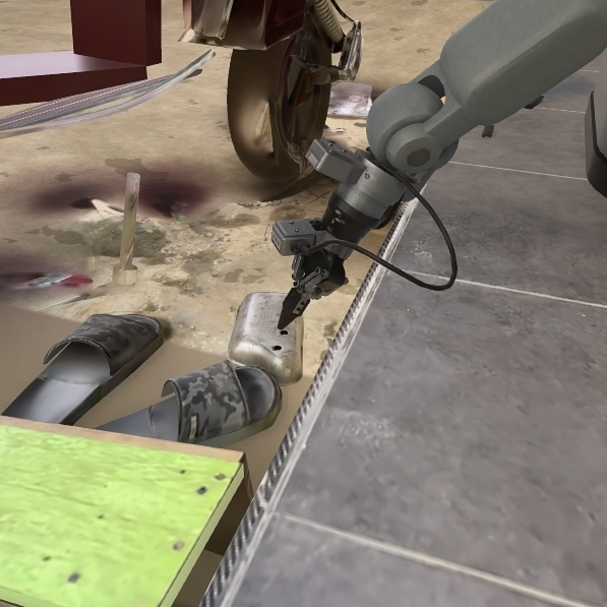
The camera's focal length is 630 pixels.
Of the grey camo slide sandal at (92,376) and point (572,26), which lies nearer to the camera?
point (572,26)

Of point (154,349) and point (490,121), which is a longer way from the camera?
point (154,349)

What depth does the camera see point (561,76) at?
about 638 millimeters

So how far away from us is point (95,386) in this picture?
about 816 millimeters

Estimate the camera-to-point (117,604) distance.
about 446 millimeters

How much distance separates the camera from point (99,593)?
about 457 millimeters

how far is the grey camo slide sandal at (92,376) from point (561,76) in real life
about 663 millimeters

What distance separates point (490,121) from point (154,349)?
about 546 millimeters

